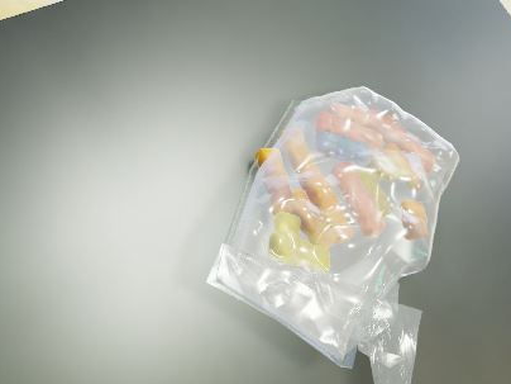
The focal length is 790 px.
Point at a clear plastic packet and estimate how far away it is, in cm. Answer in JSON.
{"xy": [285, 251], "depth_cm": 32.2}
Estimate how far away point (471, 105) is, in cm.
42.4
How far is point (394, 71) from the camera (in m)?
0.411
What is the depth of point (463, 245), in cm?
38.4
